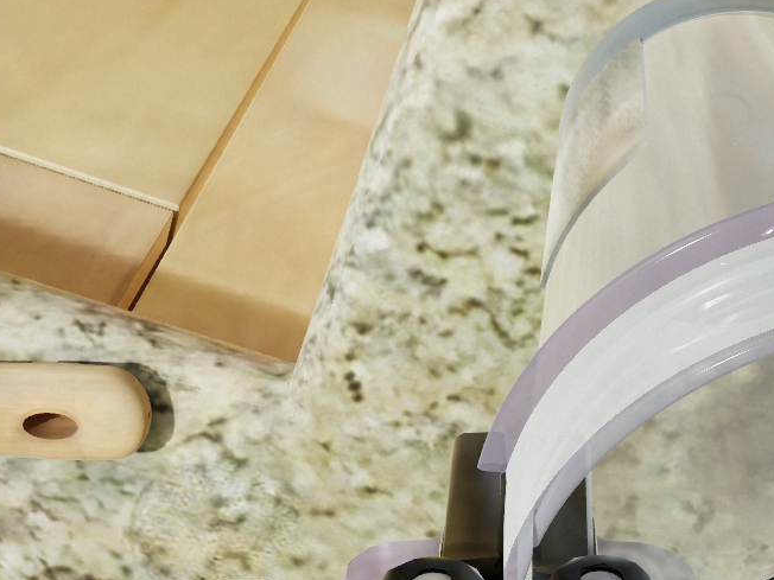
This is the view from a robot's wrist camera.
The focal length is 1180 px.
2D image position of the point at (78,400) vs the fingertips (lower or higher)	Higher.
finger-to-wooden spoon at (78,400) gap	23.6 cm.
